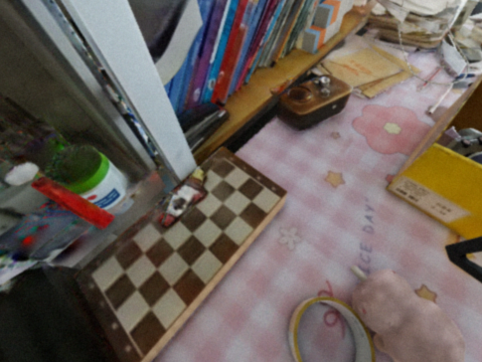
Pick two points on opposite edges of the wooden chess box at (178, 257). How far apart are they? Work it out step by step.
True size ~ 14.4 cm
Edge pixels: (136, 221), (213, 287)
Size in pixels = sqrt((213 - 136)**2 + (287 - 221)**2) = 101 px
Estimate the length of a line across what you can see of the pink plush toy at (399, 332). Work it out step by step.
True size ~ 7.6 cm
Edge pixels: (380, 350), (432, 302)
Size in pixels = sqrt((432 - 380)**2 + (350 - 302)**2) = 71 px
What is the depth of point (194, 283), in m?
0.257
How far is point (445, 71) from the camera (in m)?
0.520
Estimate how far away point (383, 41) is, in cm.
59.7
